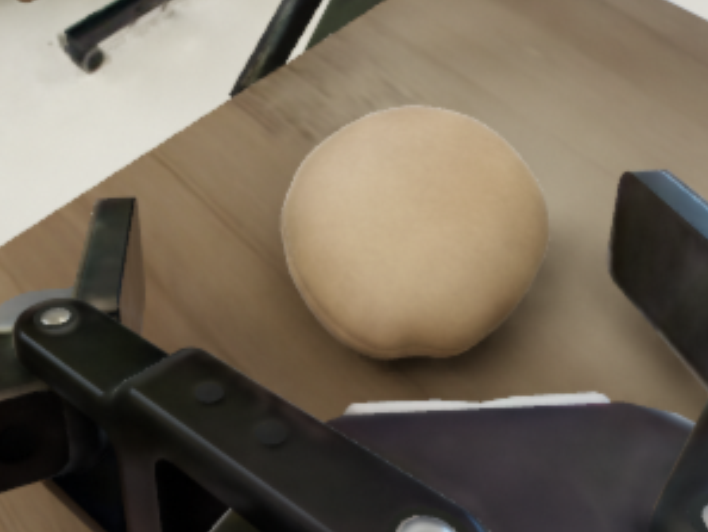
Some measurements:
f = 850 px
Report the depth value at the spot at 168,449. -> About 89 millimetres
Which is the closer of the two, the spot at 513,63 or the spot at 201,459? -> The spot at 201,459
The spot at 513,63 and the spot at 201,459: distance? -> About 179 millimetres
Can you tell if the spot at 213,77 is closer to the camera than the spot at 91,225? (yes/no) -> No
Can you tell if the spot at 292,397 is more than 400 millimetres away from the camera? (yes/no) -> No
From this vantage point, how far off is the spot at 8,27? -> About 1223 millimetres
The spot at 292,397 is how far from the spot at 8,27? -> About 1232 millimetres
